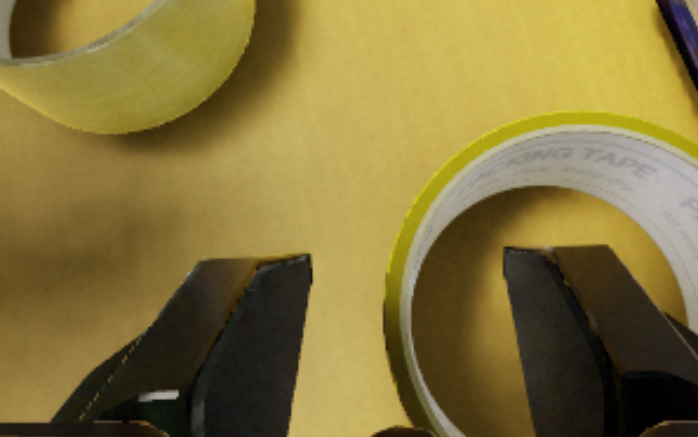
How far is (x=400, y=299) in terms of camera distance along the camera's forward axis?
0.394 ft

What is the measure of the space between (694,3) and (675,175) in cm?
4.9

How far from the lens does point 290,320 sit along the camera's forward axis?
0.085 metres

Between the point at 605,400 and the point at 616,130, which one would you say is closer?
the point at 605,400

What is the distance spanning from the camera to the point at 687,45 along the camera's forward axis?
15.1 cm

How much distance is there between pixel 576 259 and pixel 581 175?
9.6 centimetres

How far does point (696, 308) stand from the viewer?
0.150 metres

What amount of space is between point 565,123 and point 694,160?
0.092 ft

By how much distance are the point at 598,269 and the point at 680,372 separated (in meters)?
0.019

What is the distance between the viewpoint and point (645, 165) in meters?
0.131

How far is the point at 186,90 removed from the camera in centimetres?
17.5

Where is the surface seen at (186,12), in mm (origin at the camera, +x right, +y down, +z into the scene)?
(-40, -52, 151)

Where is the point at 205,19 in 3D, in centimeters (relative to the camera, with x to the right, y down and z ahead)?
(-3.7, -5.3, 15.9)

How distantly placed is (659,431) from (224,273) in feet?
0.179

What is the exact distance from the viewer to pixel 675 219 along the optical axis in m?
0.142

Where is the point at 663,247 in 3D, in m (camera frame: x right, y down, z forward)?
(0.088, 0.008, 0.157)

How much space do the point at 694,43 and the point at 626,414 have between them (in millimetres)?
144

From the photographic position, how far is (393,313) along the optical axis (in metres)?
0.120

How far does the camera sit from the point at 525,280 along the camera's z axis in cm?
8.0
